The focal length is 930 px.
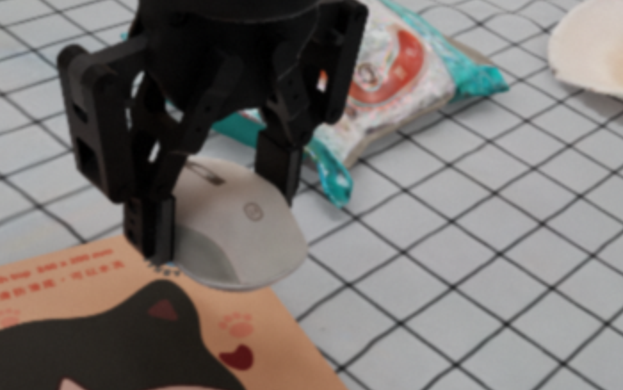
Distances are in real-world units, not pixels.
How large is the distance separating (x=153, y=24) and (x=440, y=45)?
1.218 feet

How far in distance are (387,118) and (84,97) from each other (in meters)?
0.31

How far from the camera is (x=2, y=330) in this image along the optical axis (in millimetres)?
458

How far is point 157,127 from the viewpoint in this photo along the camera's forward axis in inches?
14.73

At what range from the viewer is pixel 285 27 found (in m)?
0.38

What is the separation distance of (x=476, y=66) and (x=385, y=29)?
83mm

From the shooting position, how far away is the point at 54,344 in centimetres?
45.4

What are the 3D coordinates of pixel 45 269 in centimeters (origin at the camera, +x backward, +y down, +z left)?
(-49.4, 3.9, 13.9)

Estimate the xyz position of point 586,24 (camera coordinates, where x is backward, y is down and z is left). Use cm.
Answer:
(-79.4, -14.7, -23.7)

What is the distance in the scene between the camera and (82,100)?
1.116 feet

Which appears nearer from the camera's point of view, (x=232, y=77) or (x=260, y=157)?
(x=232, y=77)

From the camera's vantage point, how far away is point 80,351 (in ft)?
1.48

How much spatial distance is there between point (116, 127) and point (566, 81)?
0.47m

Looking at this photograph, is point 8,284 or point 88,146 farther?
point 8,284

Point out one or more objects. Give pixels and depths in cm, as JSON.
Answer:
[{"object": "white mouse", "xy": [248, 227], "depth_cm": 40.1}]

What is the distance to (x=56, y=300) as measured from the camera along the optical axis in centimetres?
47.8

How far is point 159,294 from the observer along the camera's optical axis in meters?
0.49

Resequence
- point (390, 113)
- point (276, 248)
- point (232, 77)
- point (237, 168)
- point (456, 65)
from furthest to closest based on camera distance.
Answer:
point (456, 65) → point (390, 113) → point (237, 168) → point (276, 248) → point (232, 77)
